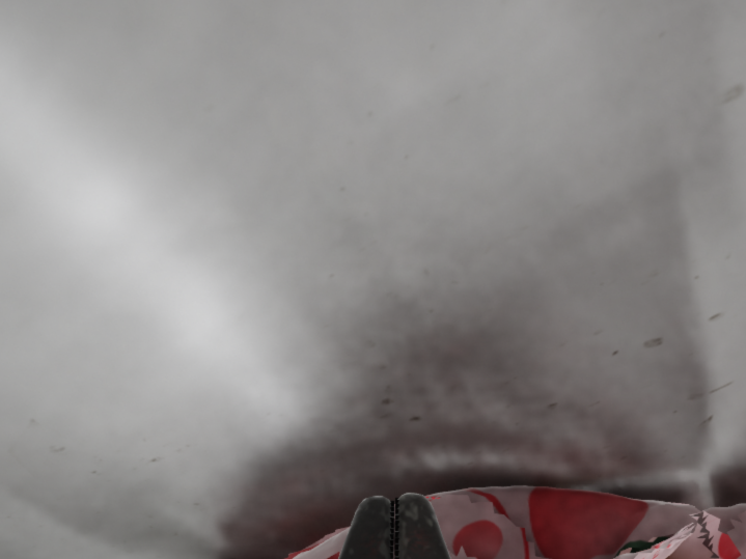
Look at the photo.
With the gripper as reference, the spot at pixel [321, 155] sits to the left.
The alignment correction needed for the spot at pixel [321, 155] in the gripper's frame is 2.0cm to the left and 3.0cm up.
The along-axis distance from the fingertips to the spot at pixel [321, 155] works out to 8.6cm.
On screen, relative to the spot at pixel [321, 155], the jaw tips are lower.
